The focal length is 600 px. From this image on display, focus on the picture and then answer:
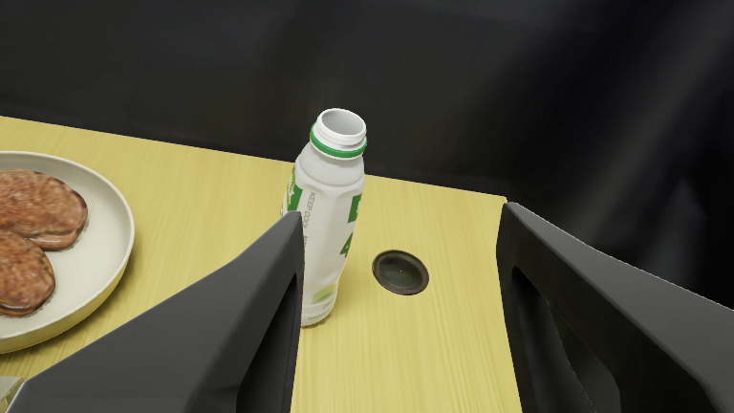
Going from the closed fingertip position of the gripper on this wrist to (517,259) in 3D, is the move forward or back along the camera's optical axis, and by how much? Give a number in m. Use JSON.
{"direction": "back", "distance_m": 0.018}

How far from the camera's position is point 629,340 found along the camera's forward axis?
0.237 ft

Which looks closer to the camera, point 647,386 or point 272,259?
point 647,386

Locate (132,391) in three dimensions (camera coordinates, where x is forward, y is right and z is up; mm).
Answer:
(61, -24, -19)

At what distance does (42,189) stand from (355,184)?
302 mm

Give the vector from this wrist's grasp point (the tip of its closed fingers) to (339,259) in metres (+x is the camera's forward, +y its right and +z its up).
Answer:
(0.346, -0.029, -0.037)

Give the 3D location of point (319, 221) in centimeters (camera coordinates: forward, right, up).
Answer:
(43.8, -3.5, -1.1)

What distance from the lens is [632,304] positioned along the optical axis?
0.248ft

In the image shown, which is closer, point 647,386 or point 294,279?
point 647,386

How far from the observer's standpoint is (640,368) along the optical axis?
0.228 ft

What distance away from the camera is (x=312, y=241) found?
1.481 ft

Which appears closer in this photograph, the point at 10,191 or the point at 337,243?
the point at 337,243

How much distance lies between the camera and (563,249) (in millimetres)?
97

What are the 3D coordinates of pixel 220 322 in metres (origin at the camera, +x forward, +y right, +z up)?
(0.076, -0.019, -0.015)

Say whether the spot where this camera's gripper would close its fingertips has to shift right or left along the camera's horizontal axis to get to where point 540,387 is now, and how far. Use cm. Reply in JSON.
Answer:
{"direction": "right", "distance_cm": 2.5}

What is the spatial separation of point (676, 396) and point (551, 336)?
5.3cm

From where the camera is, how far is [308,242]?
453 millimetres

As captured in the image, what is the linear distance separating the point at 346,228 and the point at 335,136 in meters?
0.084

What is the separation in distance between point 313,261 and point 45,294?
21.3 cm

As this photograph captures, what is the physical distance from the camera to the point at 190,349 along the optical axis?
0.227 feet

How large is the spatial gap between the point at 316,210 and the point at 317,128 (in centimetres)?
6.1

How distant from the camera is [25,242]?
494 mm

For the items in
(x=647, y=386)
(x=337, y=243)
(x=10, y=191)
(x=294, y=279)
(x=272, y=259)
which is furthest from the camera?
(x=10, y=191)

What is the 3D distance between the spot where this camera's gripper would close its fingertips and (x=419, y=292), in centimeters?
45.8

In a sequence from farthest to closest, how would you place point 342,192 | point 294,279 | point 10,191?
point 10,191, point 342,192, point 294,279

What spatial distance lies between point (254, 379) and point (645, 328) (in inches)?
2.86

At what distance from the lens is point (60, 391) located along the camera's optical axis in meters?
0.061
